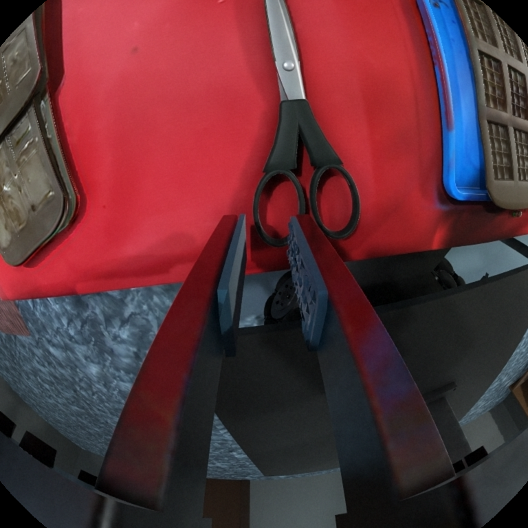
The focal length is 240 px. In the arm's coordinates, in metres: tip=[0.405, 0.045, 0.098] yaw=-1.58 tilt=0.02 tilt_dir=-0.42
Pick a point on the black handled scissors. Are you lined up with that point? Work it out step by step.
Black handled scissors: pixel (324, 157)
Going straight down, the gripper lands at: (265, 223)
Error right in the image ≈ 0.024 m
Error up in the image ≈ 0.032 m
Image right, in the arm's axes = (cos(yaw), sin(yaw)) = (cos(-1.58), sin(-1.58)) = (-0.009, -1.000)
Image up, in the arm's axes = (-sin(yaw), cos(yaw)) = (1.000, -0.009)
Move = error right · image right + error up · image up = 0.024 · (-0.009, -1.000) + 0.032 · (1.000, -0.009) = (0.032, -0.024) m
New position = tip + move = (0.405, 0.045) + (0.032, -0.024) = (0.437, 0.021) m
Distance to move = √(0.032² + (-0.024)²) = 0.040 m
Lined up (within 0.02 m)? 0.040 ≥ 0.02, so no
